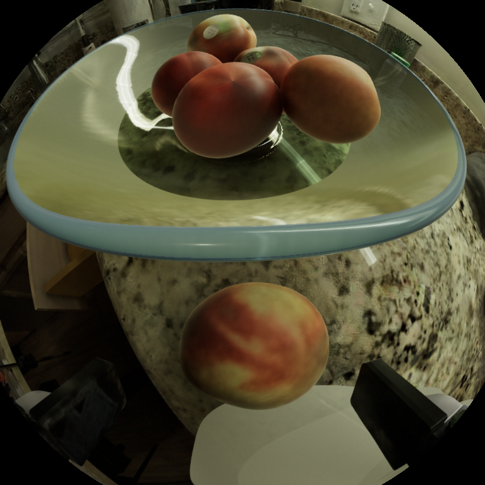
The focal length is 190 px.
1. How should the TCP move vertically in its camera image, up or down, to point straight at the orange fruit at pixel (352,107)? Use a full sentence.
In my own camera frame, to point at the orange fruit at pixel (352,107) I have to go up.
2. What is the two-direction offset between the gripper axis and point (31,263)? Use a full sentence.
Move the gripper 34.7 cm to the left and 1.6 cm up.
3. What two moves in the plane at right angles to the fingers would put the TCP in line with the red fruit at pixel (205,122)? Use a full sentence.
Depth aside, aligning with the red fruit at pixel (205,122) needs a move of 1.8 cm to the left and 11.3 cm up.
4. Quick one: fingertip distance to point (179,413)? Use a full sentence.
The straight-line distance between the gripper tips and point (179,413) is 9.0 cm.
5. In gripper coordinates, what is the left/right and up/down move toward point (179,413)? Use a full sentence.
The gripper should go 4.3 cm to the left and 7.1 cm down.
